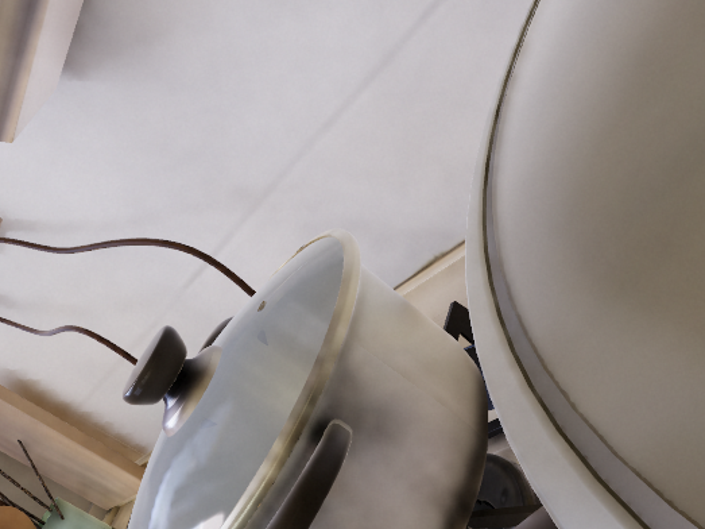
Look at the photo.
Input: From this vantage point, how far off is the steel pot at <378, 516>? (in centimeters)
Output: about 29.6 cm
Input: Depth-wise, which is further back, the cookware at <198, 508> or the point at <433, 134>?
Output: the point at <433, 134>
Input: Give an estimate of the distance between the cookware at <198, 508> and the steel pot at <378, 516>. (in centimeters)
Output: about 7.1 cm
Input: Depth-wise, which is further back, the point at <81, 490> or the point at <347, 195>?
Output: the point at <81, 490>
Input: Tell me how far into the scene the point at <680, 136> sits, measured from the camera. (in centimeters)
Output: about 8.4 cm
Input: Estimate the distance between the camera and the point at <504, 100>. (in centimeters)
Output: about 17.3 cm
